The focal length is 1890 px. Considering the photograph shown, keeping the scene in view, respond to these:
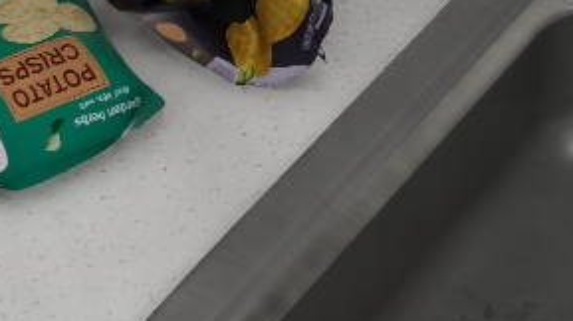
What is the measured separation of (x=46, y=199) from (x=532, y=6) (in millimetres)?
340

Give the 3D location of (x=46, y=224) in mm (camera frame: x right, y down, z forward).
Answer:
(-135, 36, 1055)

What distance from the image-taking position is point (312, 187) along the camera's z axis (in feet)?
3.515

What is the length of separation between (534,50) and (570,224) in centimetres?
12.0

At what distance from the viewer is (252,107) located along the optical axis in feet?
3.688

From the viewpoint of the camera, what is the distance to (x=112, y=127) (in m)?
1.084

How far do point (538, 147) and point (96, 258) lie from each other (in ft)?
1.144

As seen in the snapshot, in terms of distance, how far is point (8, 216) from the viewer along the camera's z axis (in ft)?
3.475

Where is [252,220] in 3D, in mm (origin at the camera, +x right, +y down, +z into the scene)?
(-19, 34, 1052)

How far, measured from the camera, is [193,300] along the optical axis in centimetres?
101.1

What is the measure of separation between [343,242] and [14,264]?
0.602 ft

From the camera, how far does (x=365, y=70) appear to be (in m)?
1.149

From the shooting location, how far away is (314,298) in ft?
3.438

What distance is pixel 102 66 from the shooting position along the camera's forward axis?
3.589 ft

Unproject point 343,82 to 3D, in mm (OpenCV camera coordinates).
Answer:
(35, -47, 1141)

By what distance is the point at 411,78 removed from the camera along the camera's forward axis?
1137 mm
